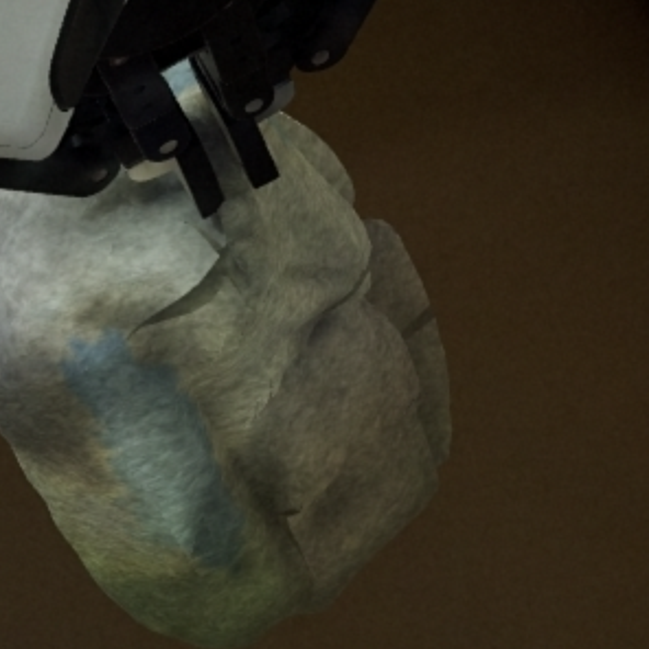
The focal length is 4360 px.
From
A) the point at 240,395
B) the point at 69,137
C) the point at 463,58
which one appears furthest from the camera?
the point at 463,58

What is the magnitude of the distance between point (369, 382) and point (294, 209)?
5.4cm

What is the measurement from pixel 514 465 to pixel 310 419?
259 millimetres

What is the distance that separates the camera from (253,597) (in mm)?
1121

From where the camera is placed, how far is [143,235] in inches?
41.74

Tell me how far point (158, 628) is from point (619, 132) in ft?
1.166

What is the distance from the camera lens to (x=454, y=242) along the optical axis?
1.394 m

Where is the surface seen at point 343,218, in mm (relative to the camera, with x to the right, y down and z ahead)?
(5, -27, 1111)

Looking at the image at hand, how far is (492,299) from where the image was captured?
138.4 centimetres

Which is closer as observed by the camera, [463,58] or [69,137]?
[69,137]

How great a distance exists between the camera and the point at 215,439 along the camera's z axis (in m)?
1.098

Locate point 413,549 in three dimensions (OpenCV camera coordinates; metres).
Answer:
(0.027, 0.069, 1.335)

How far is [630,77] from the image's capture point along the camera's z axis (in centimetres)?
144.2

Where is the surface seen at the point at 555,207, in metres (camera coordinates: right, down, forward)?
(0.075, -0.038, 1.407)

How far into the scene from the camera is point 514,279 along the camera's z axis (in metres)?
1.390

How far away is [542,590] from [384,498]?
213 millimetres

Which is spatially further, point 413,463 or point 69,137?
point 413,463

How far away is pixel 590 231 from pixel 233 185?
0.364 m

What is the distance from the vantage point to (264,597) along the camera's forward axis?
3.686 ft

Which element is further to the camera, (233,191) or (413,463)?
(413,463)

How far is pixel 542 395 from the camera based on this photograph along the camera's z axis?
4.491ft

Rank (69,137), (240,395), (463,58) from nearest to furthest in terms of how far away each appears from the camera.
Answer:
(69,137)
(240,395)
(463,58)

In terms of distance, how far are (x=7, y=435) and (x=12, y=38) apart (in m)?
0.257
